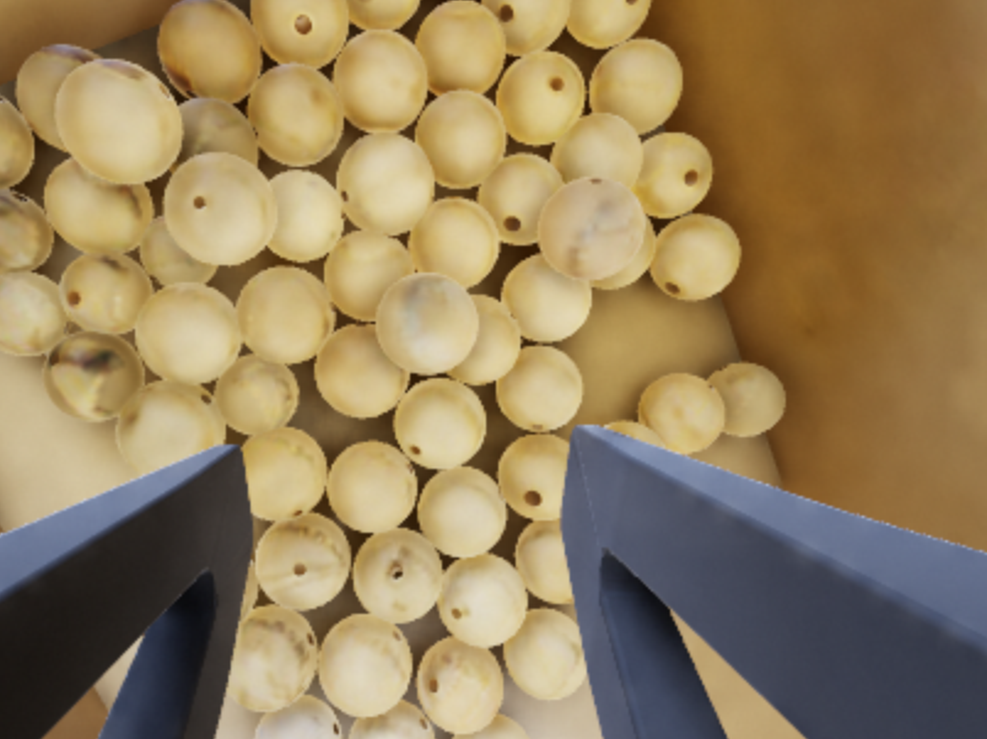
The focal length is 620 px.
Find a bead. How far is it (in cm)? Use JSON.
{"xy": [207, 207], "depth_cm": 15.4}
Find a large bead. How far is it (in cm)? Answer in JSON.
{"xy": [408, 600], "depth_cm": 18.6}
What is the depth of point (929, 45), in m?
0.134
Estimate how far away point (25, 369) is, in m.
0.189
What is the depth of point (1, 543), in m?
0.038
